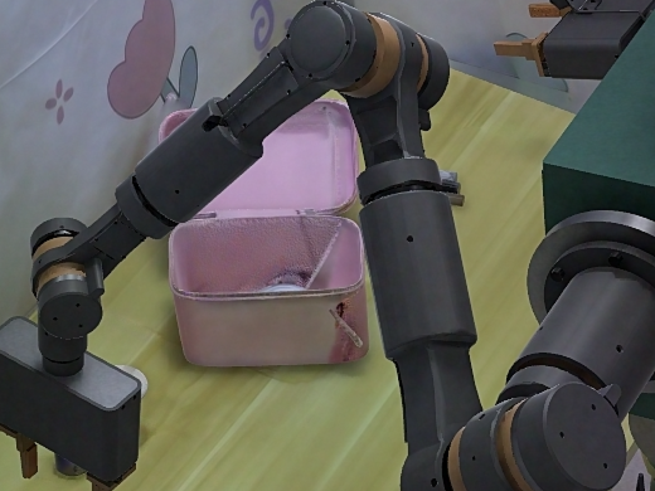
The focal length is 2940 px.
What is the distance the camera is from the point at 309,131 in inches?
115.52

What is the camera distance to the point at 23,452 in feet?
8.539

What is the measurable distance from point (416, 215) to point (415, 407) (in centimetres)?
14.7

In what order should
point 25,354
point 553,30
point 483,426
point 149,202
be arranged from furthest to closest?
point 553,30, point 25,354, point 149,202, point 483,426

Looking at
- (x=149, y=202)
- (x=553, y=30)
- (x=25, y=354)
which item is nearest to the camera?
(x=149, y=202)

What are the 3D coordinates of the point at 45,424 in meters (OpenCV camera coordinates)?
(-0.242, 0.155, 2.529)

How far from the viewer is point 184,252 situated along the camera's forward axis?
2886 mm

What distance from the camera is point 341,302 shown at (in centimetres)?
279.7

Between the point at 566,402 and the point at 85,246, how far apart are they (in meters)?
0.451

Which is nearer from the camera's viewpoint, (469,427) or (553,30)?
(469,427)

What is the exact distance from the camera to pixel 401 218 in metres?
2.253

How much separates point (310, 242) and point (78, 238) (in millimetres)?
554

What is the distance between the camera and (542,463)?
2.108 metres

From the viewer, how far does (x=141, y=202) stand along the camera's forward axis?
2364 mm

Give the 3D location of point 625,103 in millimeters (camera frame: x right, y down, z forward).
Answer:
(241, -114, 2374)

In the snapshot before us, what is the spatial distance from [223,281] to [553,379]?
781 mm

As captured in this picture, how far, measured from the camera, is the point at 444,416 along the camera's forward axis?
2.214 metres

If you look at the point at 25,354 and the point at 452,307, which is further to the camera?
the point at 25,354

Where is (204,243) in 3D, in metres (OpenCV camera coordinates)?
(-0.121, -0.002, 2.890)

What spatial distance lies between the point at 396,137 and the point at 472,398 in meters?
0.215

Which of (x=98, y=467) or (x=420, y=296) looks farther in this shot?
(x=98, y=467)

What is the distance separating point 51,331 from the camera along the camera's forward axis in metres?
2.364

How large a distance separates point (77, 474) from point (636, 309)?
2.253 feet
